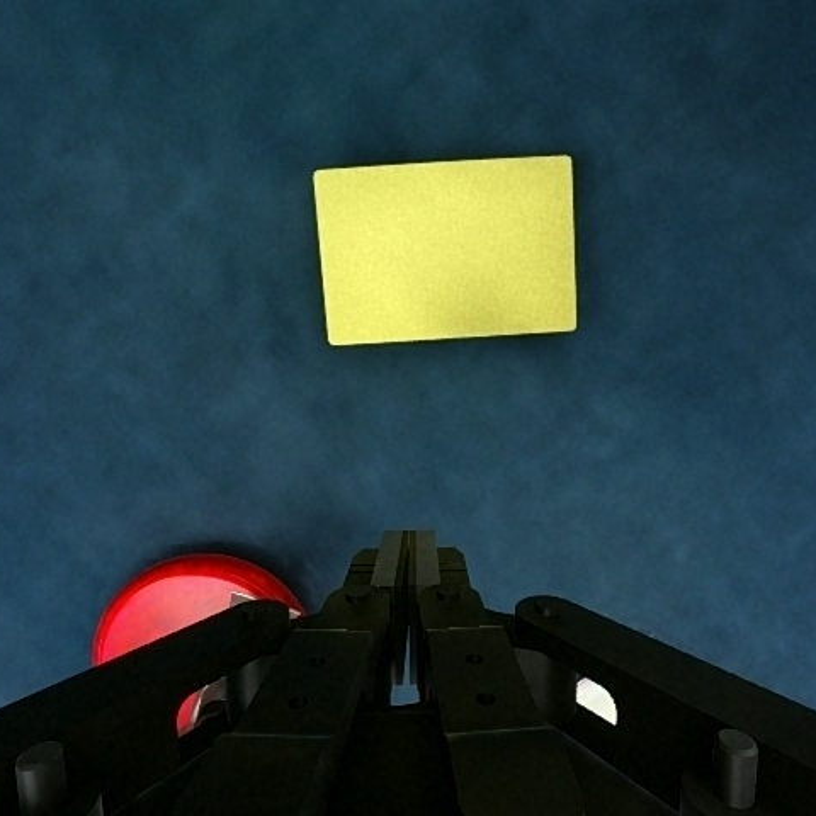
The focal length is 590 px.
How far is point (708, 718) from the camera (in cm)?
7.9
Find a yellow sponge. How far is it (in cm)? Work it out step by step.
Position in the image: (497, 218)
Endpoints: (321, 257), (574, 242)
Apparent span = √((574 − 321)² + (257 − 242)²) = 253 px
Actual span ≈ 9.7 cm
Distance from the camera = focal length × actual span / apparent span = 590 × 9.7 / 253 = 22.6 cm
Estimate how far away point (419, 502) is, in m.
0.263
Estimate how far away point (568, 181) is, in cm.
22.2
